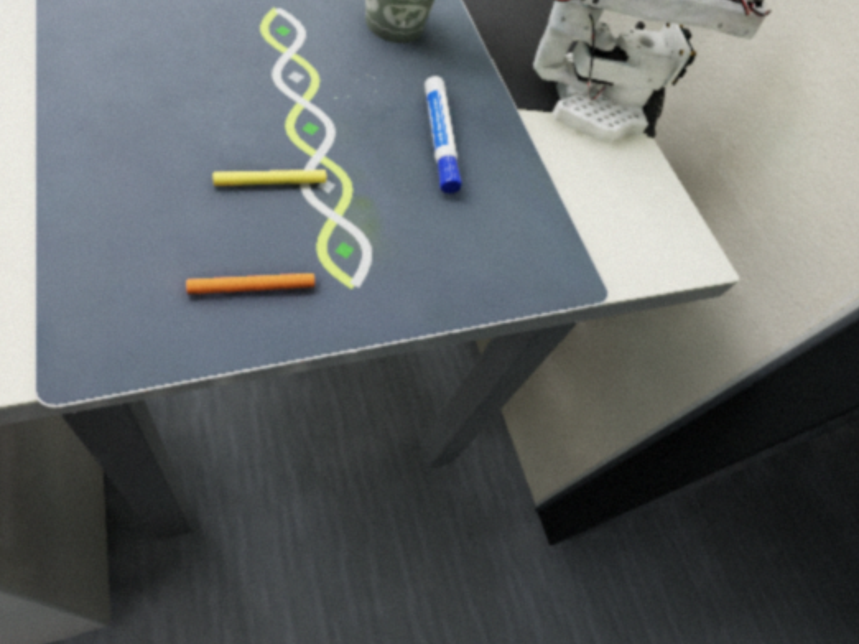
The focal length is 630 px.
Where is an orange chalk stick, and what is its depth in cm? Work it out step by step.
Location: (293, 279)
Endpoints: (186, 286), (314, 280)
Apparent span = √((314 − 186)² + (286 − 280)²) = 128 px
True span ≈ 8.0 cm
Distance = focal length × true span ÷ apparent span = 630 × 8.0 ÷ 128 = 39.4 cm
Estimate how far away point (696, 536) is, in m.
1.173
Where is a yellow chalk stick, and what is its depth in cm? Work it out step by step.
Location: (313, 175)
Endpoints: (214, 179), (325, 176)
Apparent span = √((325 − 214)² + (179 − 176)²) = 111 px
True span ≈ 7.9 cm
Distance = focal length × true span ÷ apparent span = 630 × 7.9 ÷ 111 = 44.8 cm
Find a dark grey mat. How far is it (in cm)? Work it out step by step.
Location: (423, 270)
Endpoints: (34, 191), (557, 191)
Apparent span = 557 − 34 = 523 px
True span ≈ 38.6 cm
Distance = focal length × true span ÷ apparent span = 630 × 38.6 ÷ 523 = 46.5 cm
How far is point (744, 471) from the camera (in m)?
1.267
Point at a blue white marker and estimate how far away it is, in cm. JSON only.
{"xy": [438, 101], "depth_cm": 52.9}
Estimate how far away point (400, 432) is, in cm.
115.4
